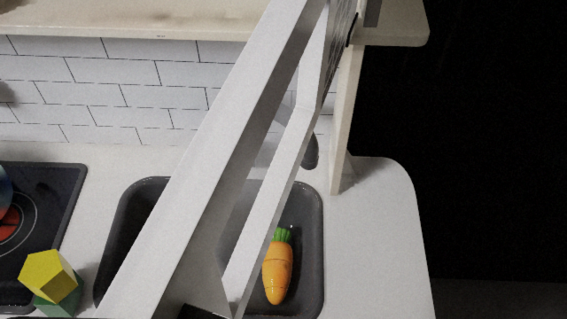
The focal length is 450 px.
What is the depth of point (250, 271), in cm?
20.0
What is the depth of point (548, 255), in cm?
109.9
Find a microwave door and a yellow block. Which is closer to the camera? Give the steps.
Microwave door: pixel (202, 276), depth ~ 12.0 cm
Yellow block: pixel (50, 267), depth ~ 41.6 cm
Compare the depths: 12.0 < 41.6
Answer: microwave door
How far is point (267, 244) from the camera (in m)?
0.22
